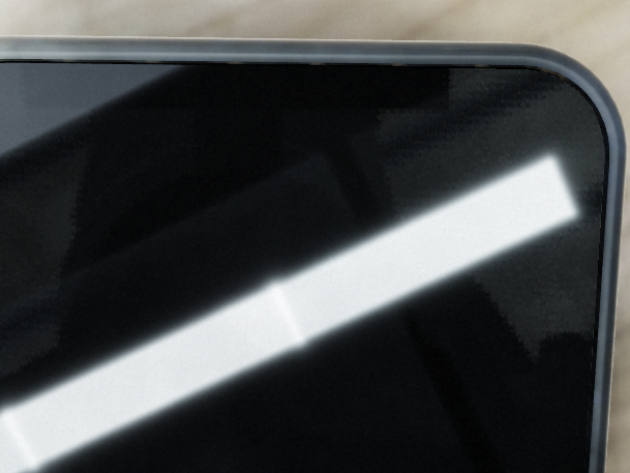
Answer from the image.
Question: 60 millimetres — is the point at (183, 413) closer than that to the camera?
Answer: no

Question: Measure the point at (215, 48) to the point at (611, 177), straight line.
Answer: about 45 millimetres

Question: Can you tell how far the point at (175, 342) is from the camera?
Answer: about 127 millimetres

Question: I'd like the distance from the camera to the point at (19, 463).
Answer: about 128 millimetres

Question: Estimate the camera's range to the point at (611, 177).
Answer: about 127 millimetres

